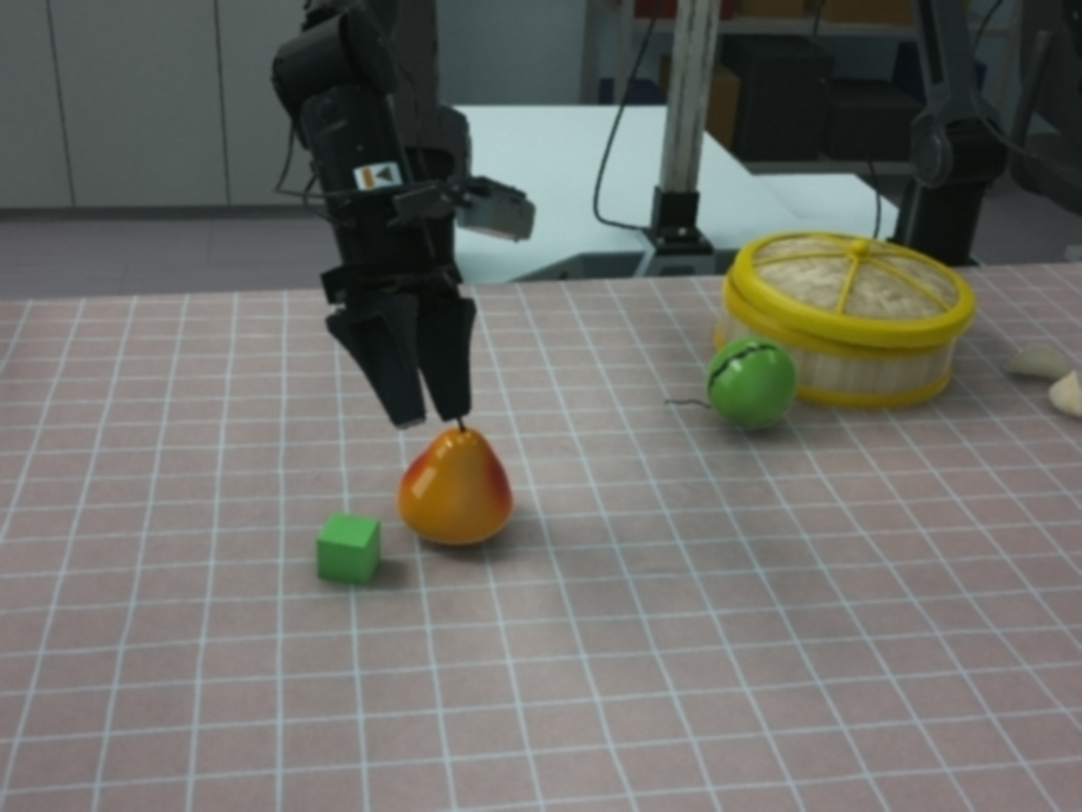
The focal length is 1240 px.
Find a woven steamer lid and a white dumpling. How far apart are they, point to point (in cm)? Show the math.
Woven steamer lid: at (810, 273), depth ≈ 110.3 cm
White dumpling: at (1054, 367), depth ≈ 115.0 cm
Difference in the image plane ≈ 25.1 cm
Depth difference = 115.0 - 110.3 = 4.7 cm
Total distance = √(difference in the image plane² + depth difference²) = √(25.1² + 4.7²) = 25.5 cm
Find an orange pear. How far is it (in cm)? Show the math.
Pixel: (470, 501)
Opposite edges: (416, 534), (496, 455)
Size in the image = √((496 - 416)² + (534 - 455)²) = 112 px
Actual size ≈ 7.7 cm
Distance from the camera = focal length × actual size / size in the image = 1240 × 7.7 / 112 = 85.2 cm
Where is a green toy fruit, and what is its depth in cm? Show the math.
Pixel: (734, 378)
Opposite edges: (711, 361), (769, 424)
Size in the image = √((769 - 711)² + (424 - 361)²) = 86 px
Actual size ≈ 7.0 cm
Distance from the camera = focal length × actual size / size in the image = 1240 × 7.0 / 86 = 100.9 cm
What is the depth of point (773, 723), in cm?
73.6
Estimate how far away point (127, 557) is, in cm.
83.8
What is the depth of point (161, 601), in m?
0.800
